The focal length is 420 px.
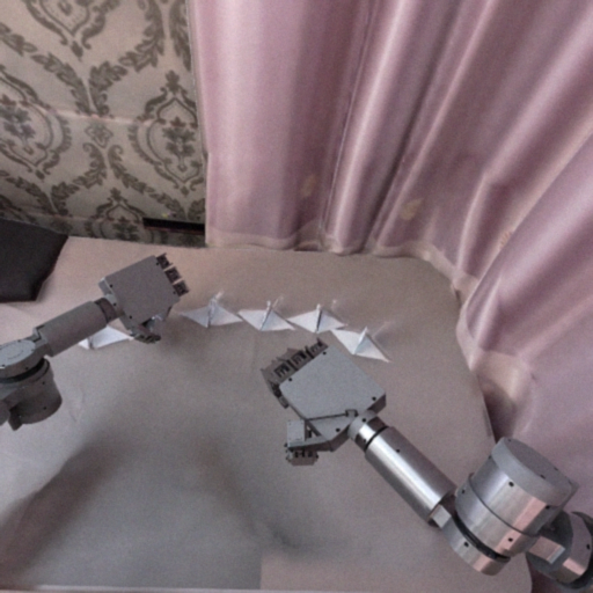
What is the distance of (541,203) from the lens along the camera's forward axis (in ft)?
2.373

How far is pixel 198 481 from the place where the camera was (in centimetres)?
72.0

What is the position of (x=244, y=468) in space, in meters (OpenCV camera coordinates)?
(-0.092, 0.306, 0.742)

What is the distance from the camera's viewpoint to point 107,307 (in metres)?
0.664

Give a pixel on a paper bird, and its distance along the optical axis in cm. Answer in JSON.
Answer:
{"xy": [257, 316], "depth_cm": 93.0}

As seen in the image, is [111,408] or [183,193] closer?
[111,408]

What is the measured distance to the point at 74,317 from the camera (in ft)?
2.053

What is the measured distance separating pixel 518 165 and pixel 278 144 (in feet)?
1.521

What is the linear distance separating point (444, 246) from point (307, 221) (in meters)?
0.345

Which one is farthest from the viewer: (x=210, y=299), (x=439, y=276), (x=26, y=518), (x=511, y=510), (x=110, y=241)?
(x=439, y=276)

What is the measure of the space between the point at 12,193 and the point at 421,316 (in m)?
1.093

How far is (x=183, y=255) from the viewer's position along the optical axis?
39.73 inches

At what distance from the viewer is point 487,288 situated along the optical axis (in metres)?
0.857

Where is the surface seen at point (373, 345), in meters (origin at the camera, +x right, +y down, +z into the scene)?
(0.171, 0.109, 0.923)

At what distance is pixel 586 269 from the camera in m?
0.628

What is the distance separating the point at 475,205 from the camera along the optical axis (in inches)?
35.51

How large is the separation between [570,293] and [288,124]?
1.858 ft

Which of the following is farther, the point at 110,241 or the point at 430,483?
the point at 110,241
